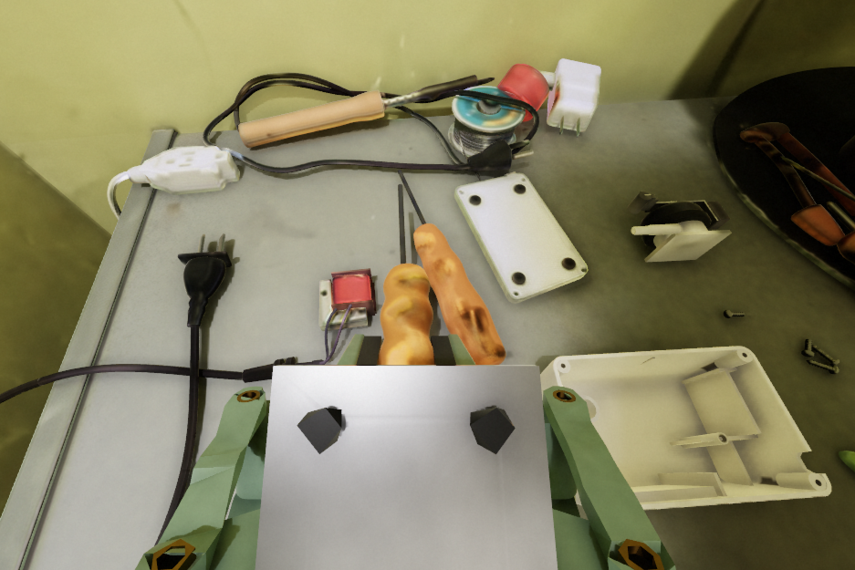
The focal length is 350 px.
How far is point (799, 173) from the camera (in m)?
0.267
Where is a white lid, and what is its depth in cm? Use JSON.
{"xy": [525, 244], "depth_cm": 23.1}
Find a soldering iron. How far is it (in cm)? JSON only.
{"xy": [328, 114], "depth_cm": 27.9}
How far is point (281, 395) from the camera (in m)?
0.035
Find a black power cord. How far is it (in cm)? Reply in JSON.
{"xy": [199, 269], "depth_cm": 20.6}
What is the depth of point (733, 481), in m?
0.157
